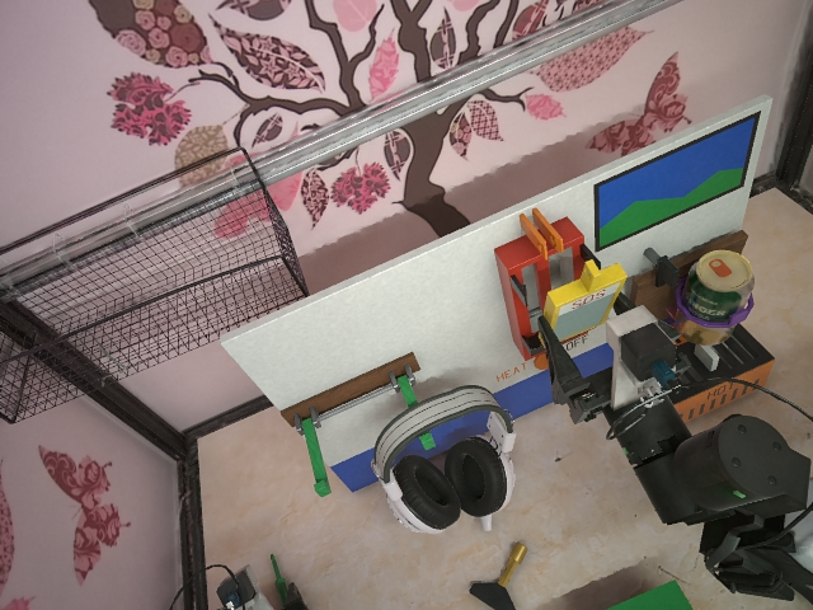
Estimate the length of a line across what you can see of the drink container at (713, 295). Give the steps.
Actual size ≈ 8.2 cm
Opposite edges: (703, 320), (733, 251)
Apparent size = √((733 - 703)² + (320 - 251)²) = 75 px
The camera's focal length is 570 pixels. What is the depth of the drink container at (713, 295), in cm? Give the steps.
Distance from the camera = focal length × actual size / apparent size = 570 × 8.2 / 75 = 62.3 cm
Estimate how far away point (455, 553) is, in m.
0.758
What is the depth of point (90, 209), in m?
0.698
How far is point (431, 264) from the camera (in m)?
0.576
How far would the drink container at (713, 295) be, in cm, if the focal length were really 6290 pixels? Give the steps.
Distance from the camera = focal length × actual size / apparent size = 6290 × 8.2 / 75 = 687.7 cm
